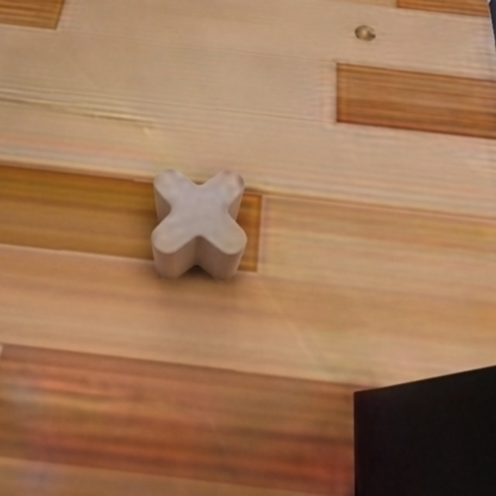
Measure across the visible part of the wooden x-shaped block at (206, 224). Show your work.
Actual span ≈ 2.1 cm
Endpoints: (159, 224), (238, 225)
Span in the image = sqrt((238 - 159)^2 + (225 - 224)^2) = 79 px
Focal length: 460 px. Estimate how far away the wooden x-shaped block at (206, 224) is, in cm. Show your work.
Depth = focal length * actual span / span in the image = 460 * 2.1 / 79 = 12.2 cm
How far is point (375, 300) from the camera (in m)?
0.143
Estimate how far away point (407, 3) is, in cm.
18.9
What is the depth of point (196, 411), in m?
0.129
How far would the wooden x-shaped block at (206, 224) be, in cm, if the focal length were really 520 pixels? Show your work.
Depth = focal length * actual span / span in the image = 520 * 2.1 / 79 = 13.8 cm
